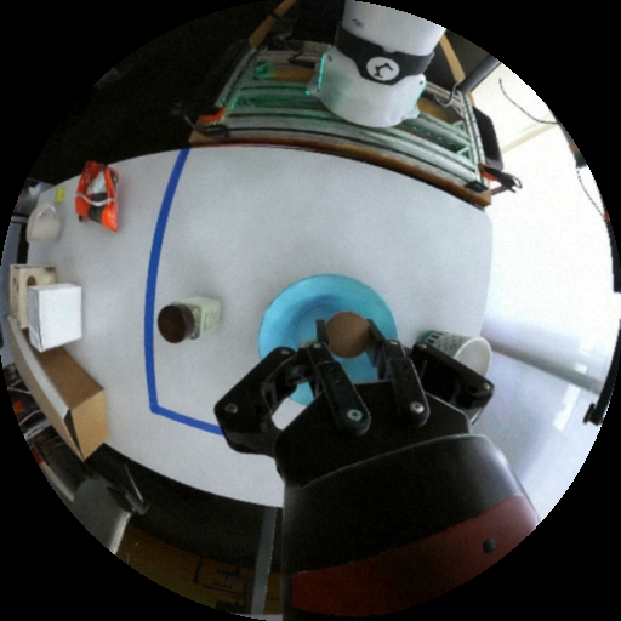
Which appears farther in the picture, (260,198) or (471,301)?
(471,301)

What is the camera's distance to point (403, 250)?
0.309 meters

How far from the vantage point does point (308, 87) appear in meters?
0.208

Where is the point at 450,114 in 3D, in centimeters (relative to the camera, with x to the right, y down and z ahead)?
(29.6, -41.4, 24.9)

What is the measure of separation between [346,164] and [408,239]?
15.7 centimetres

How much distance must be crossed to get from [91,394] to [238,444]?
1.705 feet

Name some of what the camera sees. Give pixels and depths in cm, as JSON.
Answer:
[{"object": "long brown cardboard box", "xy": [85, 391], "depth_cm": 27.1}, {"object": "small green container", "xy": [206, 323], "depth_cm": 25.9}, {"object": "white box", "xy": [67, 323], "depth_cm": 25.1}]

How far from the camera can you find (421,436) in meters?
0.063

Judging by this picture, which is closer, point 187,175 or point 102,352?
point 187,175

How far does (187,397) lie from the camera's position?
12.95 inches

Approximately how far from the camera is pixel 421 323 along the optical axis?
32.6 centimetres

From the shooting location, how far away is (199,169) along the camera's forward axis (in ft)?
0.910

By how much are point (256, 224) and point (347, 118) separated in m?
0.217

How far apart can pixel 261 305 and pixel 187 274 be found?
133mm

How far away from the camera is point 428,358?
4.33 inches

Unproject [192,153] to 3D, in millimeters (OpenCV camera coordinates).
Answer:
(-210, -279, 271)

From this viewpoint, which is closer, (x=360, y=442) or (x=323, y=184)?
(x=360, y=442)

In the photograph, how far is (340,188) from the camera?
0.961 feet
